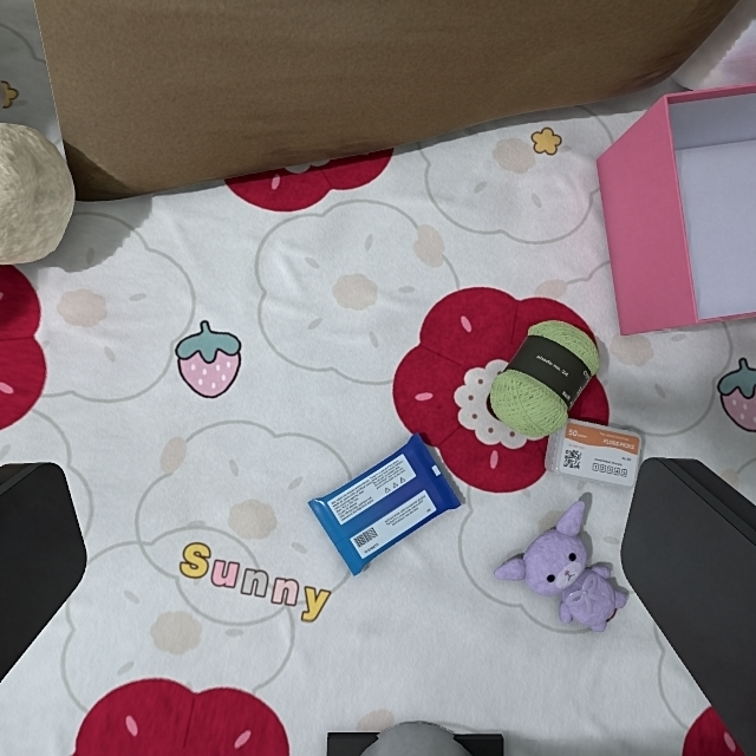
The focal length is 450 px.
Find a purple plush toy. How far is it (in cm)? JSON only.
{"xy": [593, 601], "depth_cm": 43.3}
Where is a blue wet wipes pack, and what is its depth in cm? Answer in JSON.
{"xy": [370, 504], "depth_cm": 44.1}
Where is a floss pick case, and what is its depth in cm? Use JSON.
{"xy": [610, 464], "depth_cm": 44.5}
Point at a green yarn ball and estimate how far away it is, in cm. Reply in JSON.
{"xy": [535, 393], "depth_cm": 41.2}
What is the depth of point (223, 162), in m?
0.438
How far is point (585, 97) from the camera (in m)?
0.448
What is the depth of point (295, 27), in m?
0.352
